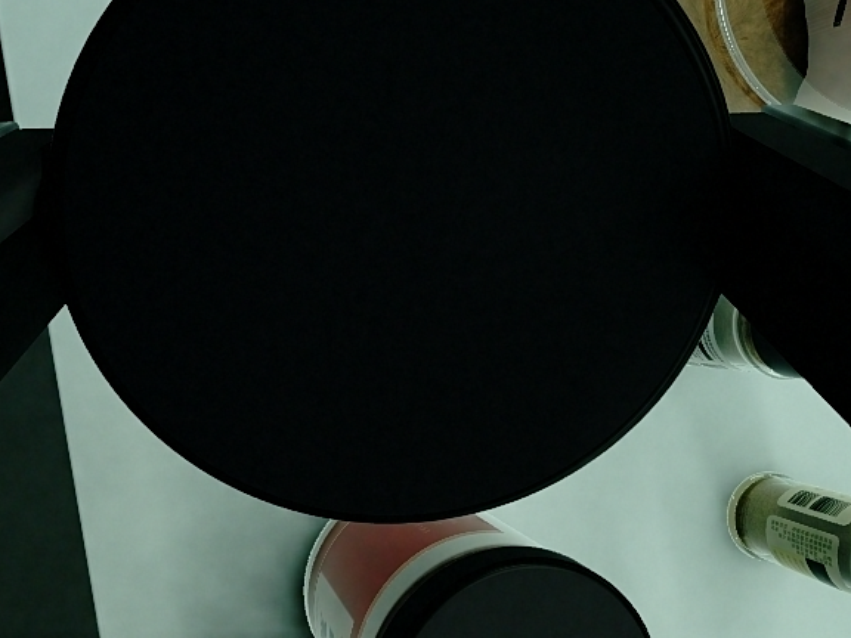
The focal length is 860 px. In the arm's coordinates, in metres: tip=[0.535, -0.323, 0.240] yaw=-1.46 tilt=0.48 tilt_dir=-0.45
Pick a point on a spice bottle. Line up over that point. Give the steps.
Spice bottle: at (767, 532)
Where the gripper would land: (240, 252)
Error right in the image ≈ 0.216 m
Error up in the image ≈ -0.120 m
Image right, in the arm's axes = (cos(yaw), sin(yaw)) = (cos(-1.46), sin(-1.46)) = (0.111, -0.994)
Image up, in the arm's axes = (-sin(yaw), cos(yaw)) = (0.994, 0.111)
Move = error right × image right + error up × image up = 0.216 × (0.111, -0.994) + (-0.120) × (0.994, 0.111) = (-0.095, -0.228) m
New position = tip + move = (0.535, -0.323) + (-0.095, -0.228) = (0.440, -0.551) m
Length of the move = √((-0.095)² + (-0.228)²) = 0.247 m
Lined up already (within 0.02 m)? 0.247 ≥ 0.02, so no
